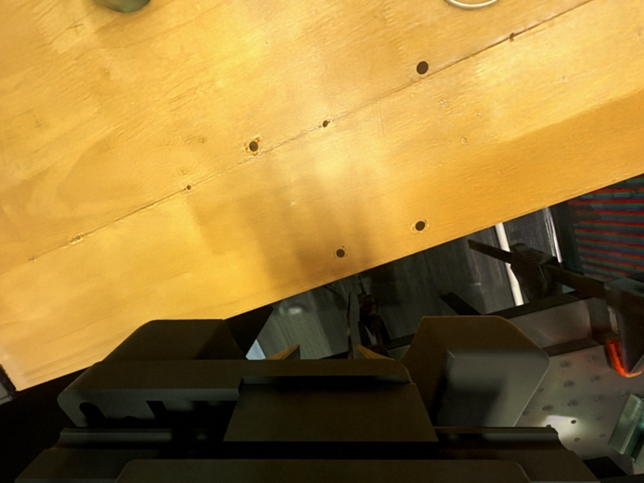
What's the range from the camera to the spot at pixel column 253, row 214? Estimated at 202 millimeters.
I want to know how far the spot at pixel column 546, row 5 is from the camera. About 155 millimeters.
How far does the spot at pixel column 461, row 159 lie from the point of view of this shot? The spot at pixel column 461, row 159 sits about 179 millimeters away.
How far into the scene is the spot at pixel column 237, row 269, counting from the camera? Roughly 215 millimeters from the viewpoint.
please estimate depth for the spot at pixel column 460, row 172 The spot at pixel column 460, row 172 sits about 181 millimeters away.
